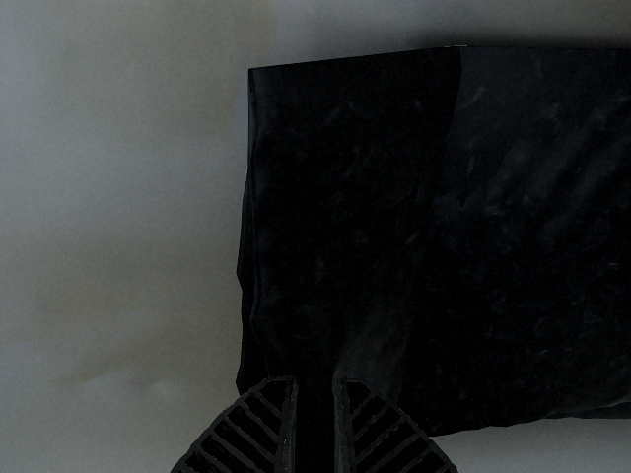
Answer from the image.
<question>Does the camera see the spot at (5,284) at a greater distance than the spot at (248,386)?</question>
<answer>Yes.</answer>
<question>I want to know how far the spot at (256,312) is from the camera. Answer in a sentence.</question>
<answer>The camera is separated from the spot at (256,312) by 4.4 in.</answer>
<question>depth check: the spot at (206,4) vs the spot at (567,236), which is farther
Answer in a sentence.</question>
<answer>Of the spot at (206,4) and the spot at (567,236), the camera is farther from the spot at (567,236).</answer>
<question>distance the spot at (256,312) and the spot at (248,386)
Answer in a sentence.</question>
<answer>The distance from the spot at (256,312) to the spot at (248,386) is 1.1 in.</answer>
<question>In this picture, how far from the camera is the spot at (85,119)? Answer in a sentence.</question>
<answer>The spot at (85,119) appears at a camera distance of 5.1 in.</answer>
<question>Give the depth of the spot at (614,55) relative to the camera. Answer in a sentence.</question>
<answer>The camera is separated from the spot at (614,55) by 4.7 in.</answer>
<question>The spot at (206,4) to the spot at (614,55), how far? Answer in a sentence.</question>
<answer>In the real scene, the spot at (206,4) and the spot at (614,55) are separated by 3.7 in, point to point.</answer>
